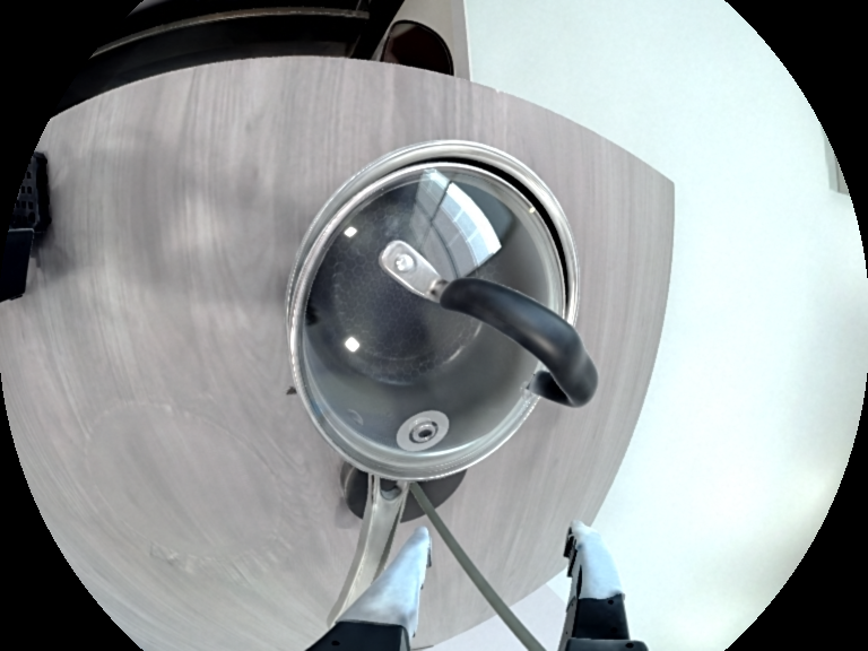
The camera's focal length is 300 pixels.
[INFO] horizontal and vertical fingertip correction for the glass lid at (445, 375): 1 centimeter to the left, 6 centimeters up
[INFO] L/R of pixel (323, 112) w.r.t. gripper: Left
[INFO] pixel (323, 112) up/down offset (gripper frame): 20 centimeters up
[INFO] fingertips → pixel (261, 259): 17 centimeters
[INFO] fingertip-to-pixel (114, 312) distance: 23 centimeters
